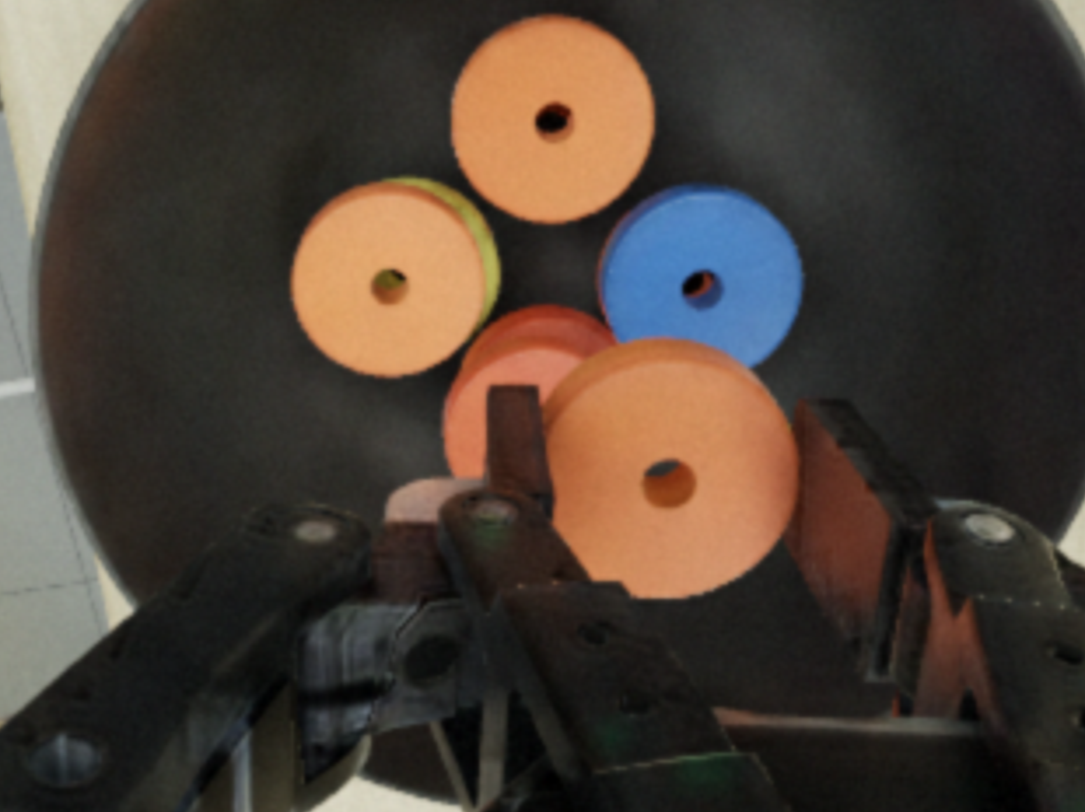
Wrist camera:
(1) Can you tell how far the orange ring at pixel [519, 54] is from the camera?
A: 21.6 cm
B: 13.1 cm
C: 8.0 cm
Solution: A
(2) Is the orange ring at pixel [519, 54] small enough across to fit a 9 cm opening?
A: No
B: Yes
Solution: B
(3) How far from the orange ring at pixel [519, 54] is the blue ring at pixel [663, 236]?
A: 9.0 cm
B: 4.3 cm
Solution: B
